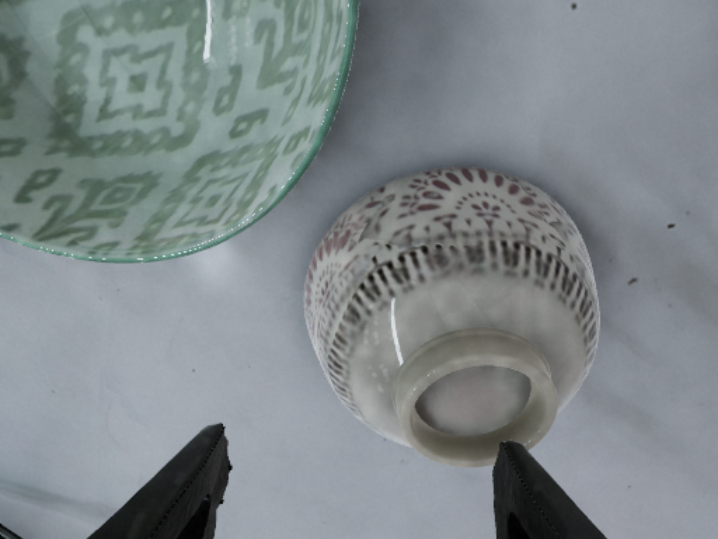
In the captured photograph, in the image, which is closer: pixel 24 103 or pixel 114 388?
pixel 24 103

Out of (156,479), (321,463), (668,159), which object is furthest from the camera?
(321,463)

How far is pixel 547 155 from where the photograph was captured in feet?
0.492

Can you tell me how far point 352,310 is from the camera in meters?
0.135

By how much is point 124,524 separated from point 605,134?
0.547ft

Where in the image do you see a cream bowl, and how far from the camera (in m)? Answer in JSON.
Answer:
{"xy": [432, 361], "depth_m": 0.121}

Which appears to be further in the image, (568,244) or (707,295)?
(707,295)

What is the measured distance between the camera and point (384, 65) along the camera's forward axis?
136 mm

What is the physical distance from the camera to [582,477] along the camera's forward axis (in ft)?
0.768

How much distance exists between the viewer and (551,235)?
13.5 cm

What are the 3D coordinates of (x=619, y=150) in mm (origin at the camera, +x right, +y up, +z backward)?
(90, 41, -149)

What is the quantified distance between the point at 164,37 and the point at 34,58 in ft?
0.114

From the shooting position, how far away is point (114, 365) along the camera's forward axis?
0.197 m

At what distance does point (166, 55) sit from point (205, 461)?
0.109 metres

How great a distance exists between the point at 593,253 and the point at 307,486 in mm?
187

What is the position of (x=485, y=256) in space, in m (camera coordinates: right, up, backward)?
(0.037, 0.004, -0.125)

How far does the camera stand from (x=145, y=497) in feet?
0.235

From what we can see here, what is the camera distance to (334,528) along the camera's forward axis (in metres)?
0.258
